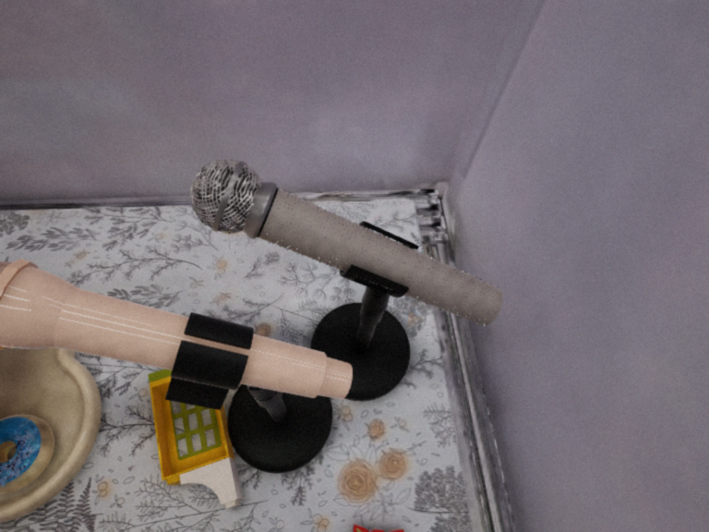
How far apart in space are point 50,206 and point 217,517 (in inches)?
18.48

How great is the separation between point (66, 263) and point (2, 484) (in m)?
0.253

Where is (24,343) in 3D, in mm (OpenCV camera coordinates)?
(-176, 41, 233)

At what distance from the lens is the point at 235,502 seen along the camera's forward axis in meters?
0.412

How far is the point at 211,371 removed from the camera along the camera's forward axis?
0.257 metres

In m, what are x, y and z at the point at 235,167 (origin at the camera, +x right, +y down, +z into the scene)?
(-0.074, -0.061, 0.272)

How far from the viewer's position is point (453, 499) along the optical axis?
17.72 inches

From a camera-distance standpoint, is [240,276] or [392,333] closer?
[392,333]

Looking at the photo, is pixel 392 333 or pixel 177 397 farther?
pixel 392 333

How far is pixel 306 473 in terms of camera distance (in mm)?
453

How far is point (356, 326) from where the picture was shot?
519mm

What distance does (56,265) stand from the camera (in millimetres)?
545

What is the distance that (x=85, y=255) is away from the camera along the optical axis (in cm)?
55.4

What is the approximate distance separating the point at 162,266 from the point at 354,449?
32.4cm

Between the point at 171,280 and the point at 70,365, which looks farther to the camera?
the point at 171,280

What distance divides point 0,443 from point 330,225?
40.2 centimetres

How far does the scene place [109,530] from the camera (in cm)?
41.9
